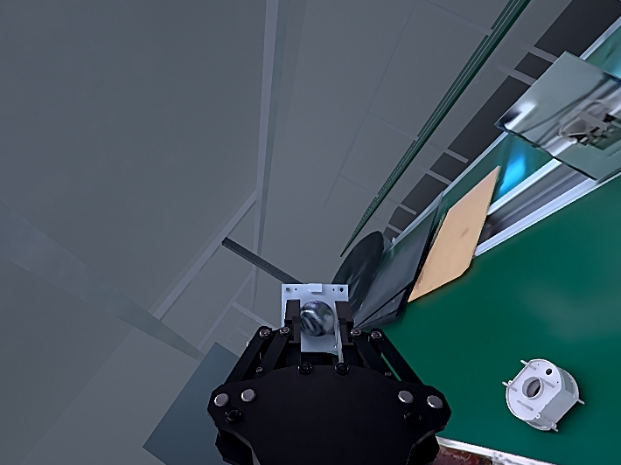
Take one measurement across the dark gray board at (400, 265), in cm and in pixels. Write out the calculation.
Real span ≈ 53.4 cm
Edge pixels: (377, 311), (439, 194)
Span in the image = √((439 - 377)² + (311 - 194)²) = 132 px
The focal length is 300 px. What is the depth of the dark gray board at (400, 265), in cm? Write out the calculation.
Depth = focal length · real span / span in the image = 300 · 53.4 / 132 = 121.4 cm
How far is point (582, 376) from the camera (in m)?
0.328
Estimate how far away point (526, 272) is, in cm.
51.2
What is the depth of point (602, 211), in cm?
43.0
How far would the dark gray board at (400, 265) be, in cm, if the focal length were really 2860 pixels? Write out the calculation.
Depth = focal length · real span / span in the image = 2860 · 53.4 / 132 = 1157.0 cm
